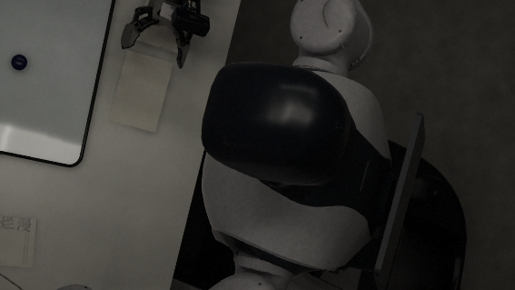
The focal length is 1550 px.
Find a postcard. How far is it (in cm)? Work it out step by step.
Location: (143, 69)
Opposite edges: (131, 126), (150, 56)
Size in pixels = sqrt((150 - 131)**2 + (126 - 56)**2) = 73 px
Physical size ~ 14.2 cm
Depth = focal length * physical size / size in pixels = 1550 * 14.2 / 73 = 301.5 cm
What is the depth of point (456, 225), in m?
3.48
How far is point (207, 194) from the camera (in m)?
2.47
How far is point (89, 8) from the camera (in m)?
3.00
